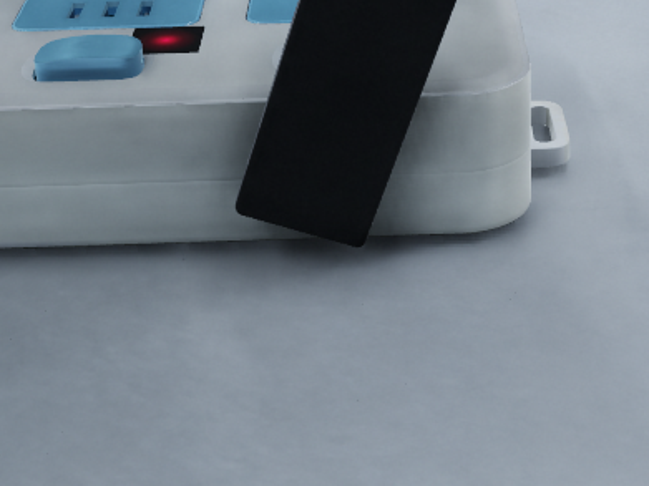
Input: Need depth of the point at x=490, y=213 from the camera. Use centimeters. Tell me briefly.
Output: Close to 26 cm.
Input: What's the depth to the point at x=344, y=196, in centimeters? Tell me briefly.
Output: Somewhere near 25 cm.
Input: how far is the point at x=14, y=70 from the point at x=490, y=213 in real life
Use centimeters. Answer in a sentence.
Output: I'd say 8 cm.
